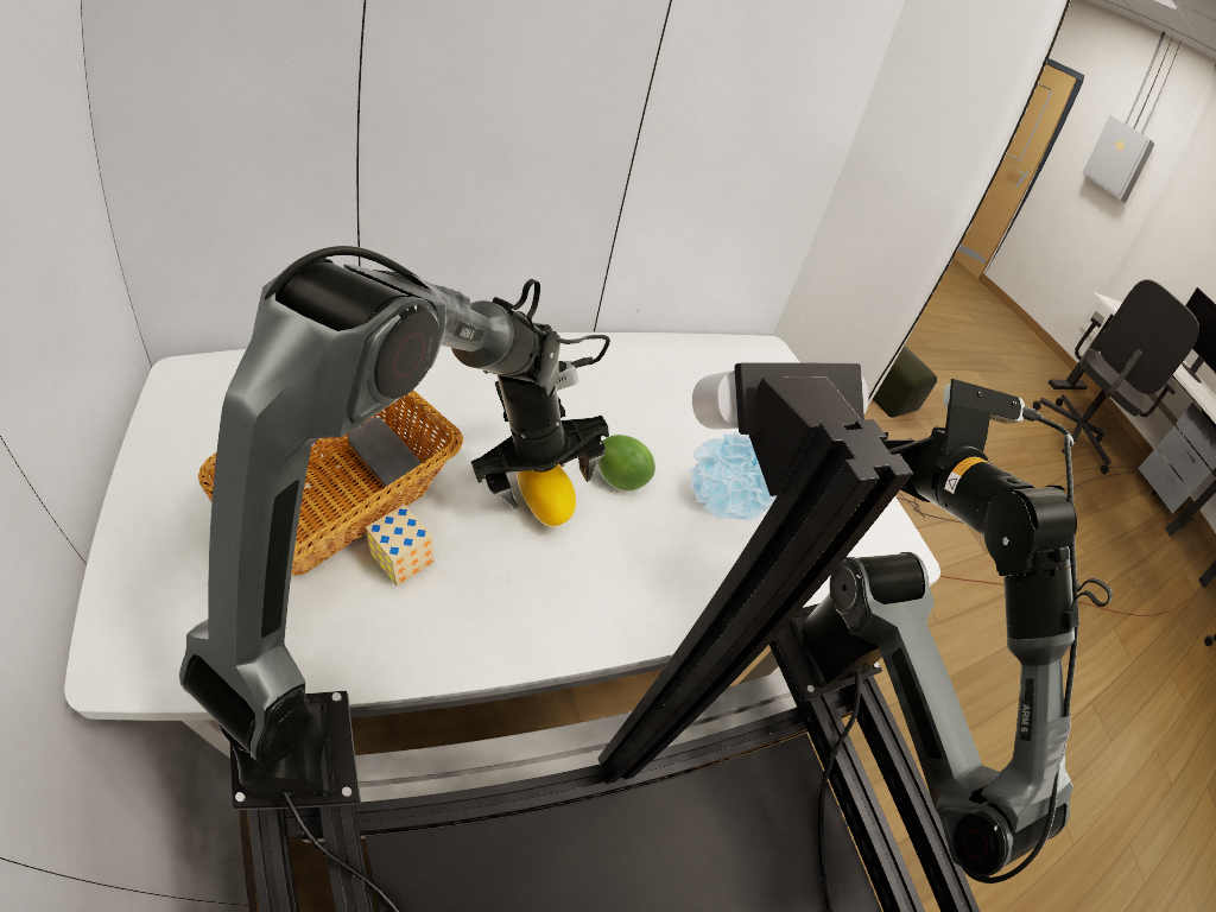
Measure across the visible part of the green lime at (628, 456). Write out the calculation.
Real size ≈ 7.2 cm
Opposite edges: (621, 490), (633, 437)
Size in the image = √((633 - 621)² + (490 - 437)²) = 54 px
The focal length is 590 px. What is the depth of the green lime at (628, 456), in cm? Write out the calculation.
Depth = focal length × real size / size in the image = 590 × 7.2 / 54 = 78.7 cm
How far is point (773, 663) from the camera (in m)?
1.105
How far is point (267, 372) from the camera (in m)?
0.267
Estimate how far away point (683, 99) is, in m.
0.754
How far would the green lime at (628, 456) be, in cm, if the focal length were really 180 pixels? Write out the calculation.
Depth = focal length × real size / size in the image = 180 × 7.2 / 54 = 24.0 cm
